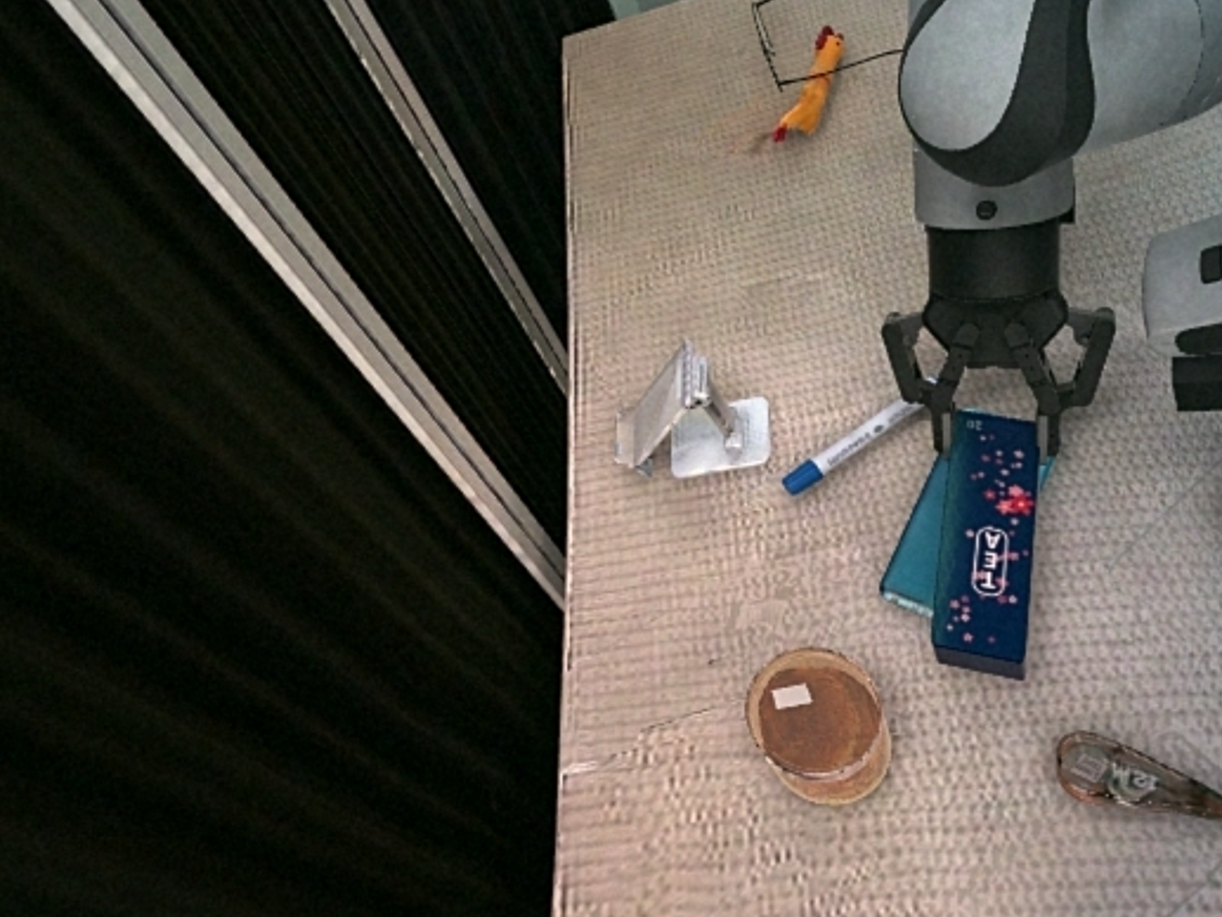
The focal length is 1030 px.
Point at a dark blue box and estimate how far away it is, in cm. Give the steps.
Location: (1005, 480)
Endpoints: (977, 670), (1002, 416)
Size in pixels = √((1002 − 977)² + (670 − 416)²) = 255 px
True size ≈ 17.3 cm
Distance from the camera = focal length × true size ÷ size in pixels = 1030 × 17.3 ÷ 255 = 69.9 cm
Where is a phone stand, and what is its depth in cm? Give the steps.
Location: (743, 438)
Endpoints: (616, 408), (767, 408)
Size in pixels = 767 − 616 = 151 px
True size ≈ 11.9 cm
Distance from the camera = focal length × true size ÷ size in pixels = 1030 × 11.9 ÷ 151 = 81.2 cm
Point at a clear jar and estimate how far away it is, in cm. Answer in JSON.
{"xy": [878, 769], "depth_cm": 62.3}
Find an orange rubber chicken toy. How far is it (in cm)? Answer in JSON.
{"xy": [823, 48], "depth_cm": 99.9}
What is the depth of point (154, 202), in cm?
47.7
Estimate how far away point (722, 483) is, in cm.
80.4
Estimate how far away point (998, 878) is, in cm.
59.0
